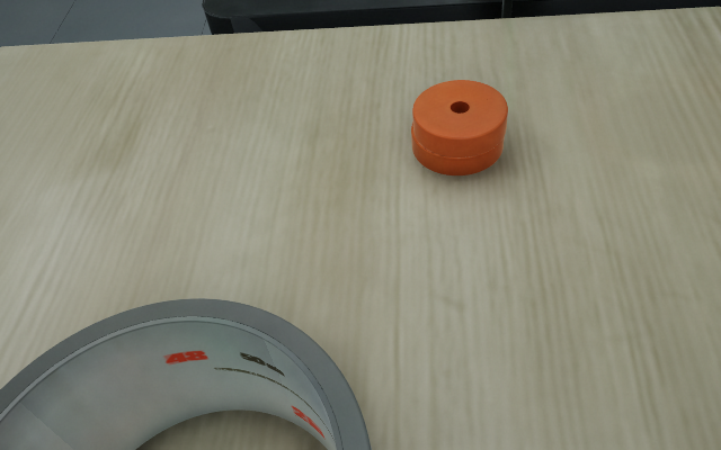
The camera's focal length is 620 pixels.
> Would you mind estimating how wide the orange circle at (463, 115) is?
3.5 cm or so.
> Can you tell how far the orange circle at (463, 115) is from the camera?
Looks like 23.3 cm.
